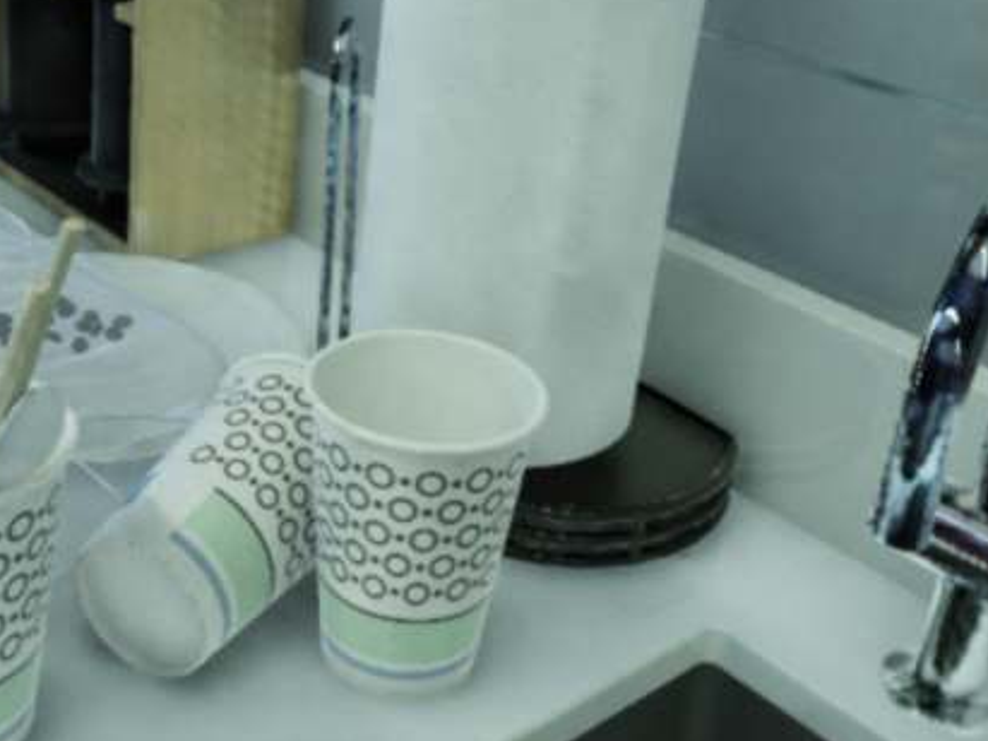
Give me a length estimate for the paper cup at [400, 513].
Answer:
0.135 meters
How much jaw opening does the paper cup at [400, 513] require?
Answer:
0.071 meters
